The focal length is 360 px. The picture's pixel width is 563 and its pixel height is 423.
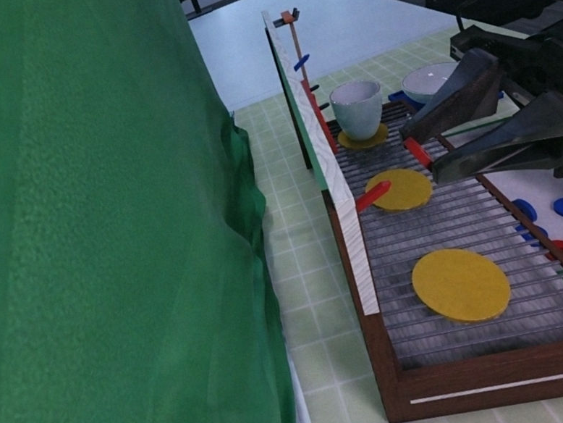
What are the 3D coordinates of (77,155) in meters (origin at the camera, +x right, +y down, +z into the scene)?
(-0.108, -0.030, 0.175)

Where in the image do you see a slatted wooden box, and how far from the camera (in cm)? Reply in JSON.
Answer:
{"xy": [522, 334], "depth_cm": 32.5}

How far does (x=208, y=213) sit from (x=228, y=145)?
1.148 ft

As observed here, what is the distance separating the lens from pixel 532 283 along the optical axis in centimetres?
35.2

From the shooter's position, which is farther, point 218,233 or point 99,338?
point 218,233

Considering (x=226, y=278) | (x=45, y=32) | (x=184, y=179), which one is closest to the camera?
(x=45, y=32)

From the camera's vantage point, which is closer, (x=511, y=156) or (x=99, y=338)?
(x=99, y=338)

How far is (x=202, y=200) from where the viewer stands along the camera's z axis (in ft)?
1.135

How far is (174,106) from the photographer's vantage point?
371 mm

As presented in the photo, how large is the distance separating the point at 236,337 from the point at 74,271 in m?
0.181

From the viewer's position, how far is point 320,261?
515mm

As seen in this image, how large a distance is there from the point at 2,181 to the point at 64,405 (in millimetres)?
91

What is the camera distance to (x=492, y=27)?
893 mm

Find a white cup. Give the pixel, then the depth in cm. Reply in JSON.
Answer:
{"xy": [350, 109], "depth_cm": 51.2}

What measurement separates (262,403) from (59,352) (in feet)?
0.639

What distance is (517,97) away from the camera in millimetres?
253

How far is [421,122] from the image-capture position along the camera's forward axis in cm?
25.4

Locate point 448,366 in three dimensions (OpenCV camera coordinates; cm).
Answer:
(12.4, 11.5, 31.9)

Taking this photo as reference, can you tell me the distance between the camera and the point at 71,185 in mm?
167
